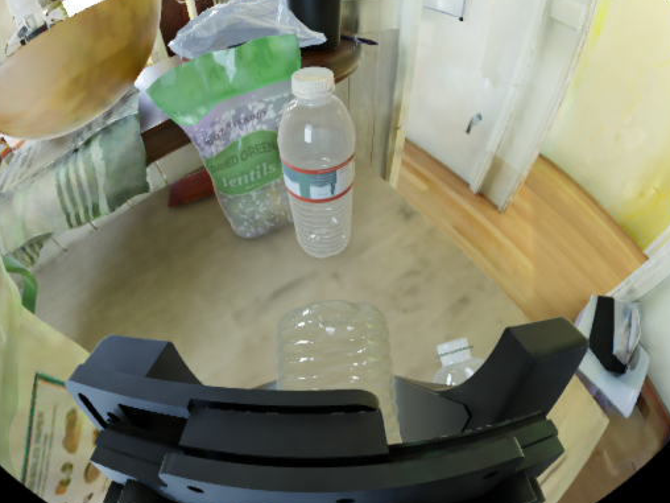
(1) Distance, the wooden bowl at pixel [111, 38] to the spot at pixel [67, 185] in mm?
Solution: 144
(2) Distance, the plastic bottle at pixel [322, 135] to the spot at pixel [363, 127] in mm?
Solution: 485
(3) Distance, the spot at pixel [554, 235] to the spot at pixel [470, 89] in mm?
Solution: 992
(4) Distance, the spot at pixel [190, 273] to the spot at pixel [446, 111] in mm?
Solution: 1639
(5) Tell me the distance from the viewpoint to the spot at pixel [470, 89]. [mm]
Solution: 1246
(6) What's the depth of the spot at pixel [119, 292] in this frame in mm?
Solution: 299
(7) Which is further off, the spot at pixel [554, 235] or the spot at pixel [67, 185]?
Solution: spot at pixel [554, 235]
